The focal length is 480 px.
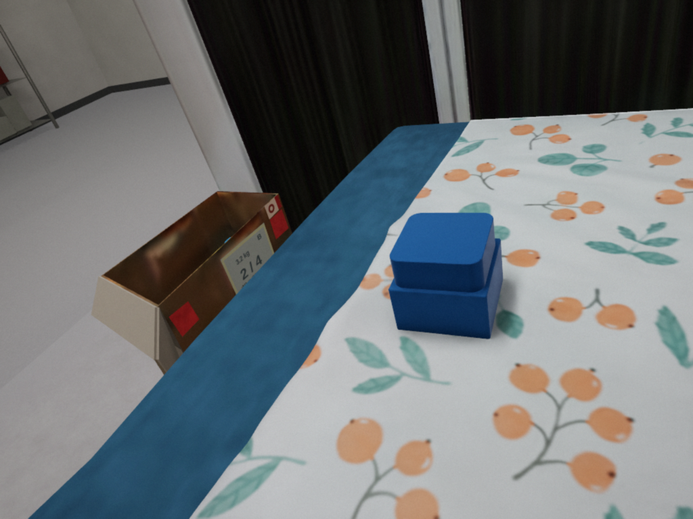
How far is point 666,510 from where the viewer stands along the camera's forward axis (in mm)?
207

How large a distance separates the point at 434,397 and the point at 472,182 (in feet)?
0.883

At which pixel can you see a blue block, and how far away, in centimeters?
[453, 272], 29.0 centimeters

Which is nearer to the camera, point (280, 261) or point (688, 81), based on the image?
point (280, 261)

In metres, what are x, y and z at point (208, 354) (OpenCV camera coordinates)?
(-0.104, 0.072, 0.364)

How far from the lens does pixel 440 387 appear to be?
28.7cm

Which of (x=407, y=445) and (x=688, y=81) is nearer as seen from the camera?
(x=407, y=445)

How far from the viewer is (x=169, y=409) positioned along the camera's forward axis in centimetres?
32.7

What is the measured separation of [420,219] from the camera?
33.5 centimetres

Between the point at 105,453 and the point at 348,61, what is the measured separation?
583 millimetres

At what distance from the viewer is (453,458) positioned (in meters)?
0.248

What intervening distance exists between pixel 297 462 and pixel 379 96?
58.5 cm

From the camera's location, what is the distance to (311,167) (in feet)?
2.454

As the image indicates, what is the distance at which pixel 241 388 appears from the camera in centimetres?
32.7

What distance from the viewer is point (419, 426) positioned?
26.9 centimetres

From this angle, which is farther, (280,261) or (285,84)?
(285,84)

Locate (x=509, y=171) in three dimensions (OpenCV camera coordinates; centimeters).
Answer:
(16.5, -8.9, 48.8)

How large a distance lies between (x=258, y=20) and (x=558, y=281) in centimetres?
51.5
